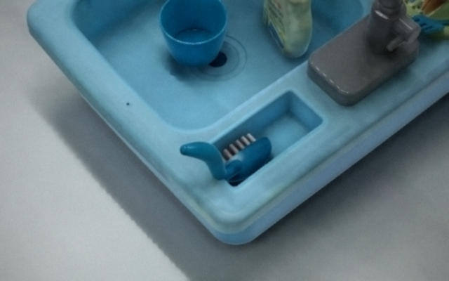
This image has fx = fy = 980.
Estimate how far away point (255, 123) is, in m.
0.751
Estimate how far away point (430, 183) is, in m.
0.824
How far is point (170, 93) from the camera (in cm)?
82.8
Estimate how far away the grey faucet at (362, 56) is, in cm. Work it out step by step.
Real size ≈ 8.5 cm
Endpoints: (323, 90), (410, 17)
Size in the image = √((410 - 323)² + (90 - 17)²) = 114 px
Depth = focal length × real size / size in the image = 980 × 8.5 / 114 = 73.1 cm
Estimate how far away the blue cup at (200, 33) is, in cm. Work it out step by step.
Real size ≈ 5.3 cm
Endpoints: (162, 33), (225, 33)
Size in the image = 225 - 162 = 63 px
Depth = focal length × real size / size in the image = 980 × 5.3 / 63 = 82.4 cm
